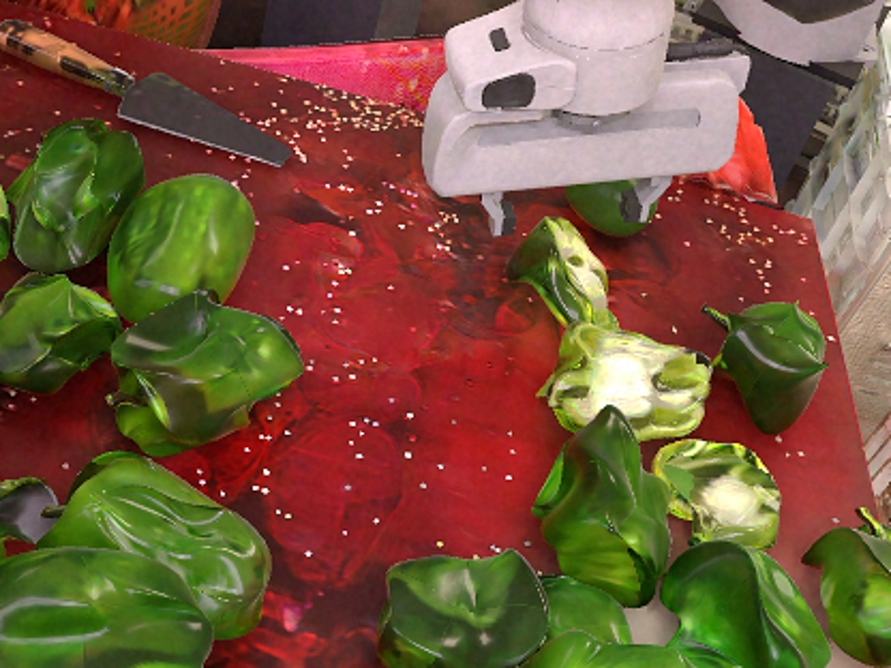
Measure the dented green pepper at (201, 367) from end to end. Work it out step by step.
Actual span: about 11.1 cm
Edges: (115, 411), (284, 327)
Span in the image = sqrt((284 - 115)^2 + (411 - 327)^2) = 189 px
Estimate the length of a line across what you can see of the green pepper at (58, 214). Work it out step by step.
Actual span: about 10.3 cm
Edges: (27, 265), (110, 131)
Span in the image = sqrt((110 - 27)^2 + (265 - 131)^2) = 158 px
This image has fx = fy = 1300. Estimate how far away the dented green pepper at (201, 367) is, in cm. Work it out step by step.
Distance from the camera = focal length * actual span / span in the image = 1300 * 11.1 / 189 = 76.3 cm
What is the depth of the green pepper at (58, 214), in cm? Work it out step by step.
Distance from the camera = focal length * actual span / span in the image = 1300 * 10.3 / 158 = 84.7 cm
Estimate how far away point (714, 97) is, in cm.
80.6
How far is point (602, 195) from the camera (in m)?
0.98
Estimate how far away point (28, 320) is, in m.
0.75
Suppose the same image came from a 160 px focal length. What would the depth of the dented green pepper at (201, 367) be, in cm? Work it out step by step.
Distance from the camera = focal length * actual span / span in the image = 160 * 11.1 / 189 = 9.4 cm
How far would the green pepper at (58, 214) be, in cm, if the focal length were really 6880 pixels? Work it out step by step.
Distance from the camera = focal length * actual span / span in the image = 6880 * 10.3 / 158 = 448.5 cm
